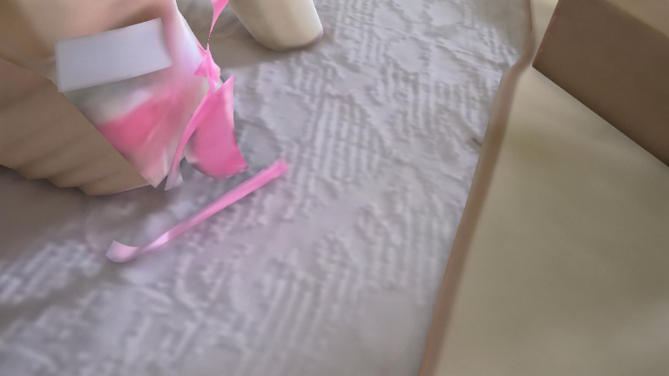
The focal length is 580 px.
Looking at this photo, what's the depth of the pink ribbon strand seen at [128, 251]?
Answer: about 25 cm
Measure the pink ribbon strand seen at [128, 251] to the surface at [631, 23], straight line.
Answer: about 28 cm
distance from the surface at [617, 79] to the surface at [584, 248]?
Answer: about 11 cm
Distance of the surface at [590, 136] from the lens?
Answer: about 33 cm
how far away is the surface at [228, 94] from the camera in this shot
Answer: about 25 cm
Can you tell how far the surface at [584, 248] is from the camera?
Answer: about 28 cm
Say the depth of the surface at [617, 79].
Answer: about 32 cm
